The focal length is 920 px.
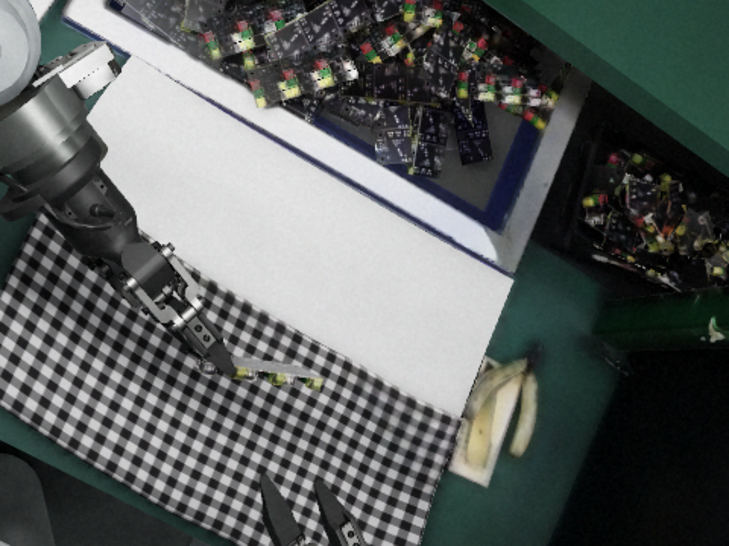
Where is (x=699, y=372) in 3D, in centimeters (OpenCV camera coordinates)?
(33.3, 9.9, 93.5)

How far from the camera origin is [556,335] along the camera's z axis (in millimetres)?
1025

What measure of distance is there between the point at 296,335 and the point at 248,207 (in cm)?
13.6

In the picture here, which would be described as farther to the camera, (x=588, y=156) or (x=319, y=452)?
(x=588, y=156)

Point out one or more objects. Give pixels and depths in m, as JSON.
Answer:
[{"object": "flat white sheet", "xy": [149, 131], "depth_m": 0.873}, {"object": "circuit board strip", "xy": [269, 367], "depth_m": 0.712}, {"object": "blue edged tray", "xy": [495, 225], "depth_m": 1.007}]

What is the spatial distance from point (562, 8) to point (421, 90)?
404mm

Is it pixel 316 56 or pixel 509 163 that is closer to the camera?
pixel 316 56

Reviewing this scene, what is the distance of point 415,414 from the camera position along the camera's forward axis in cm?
93.4

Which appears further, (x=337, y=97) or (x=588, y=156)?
(x=588, y=156)

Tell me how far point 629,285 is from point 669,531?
31.4cm

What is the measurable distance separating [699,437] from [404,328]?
0.981 ft

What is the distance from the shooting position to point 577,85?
1.04 meters

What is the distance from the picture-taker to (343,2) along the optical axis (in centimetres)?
91.0

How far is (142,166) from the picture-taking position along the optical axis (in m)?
0.87

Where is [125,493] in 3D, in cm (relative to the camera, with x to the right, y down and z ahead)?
(-22.2, 20.5, 84.4)

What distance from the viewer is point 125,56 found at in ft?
2.88

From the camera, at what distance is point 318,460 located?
89.4 centimetres

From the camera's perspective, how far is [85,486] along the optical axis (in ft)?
4.29
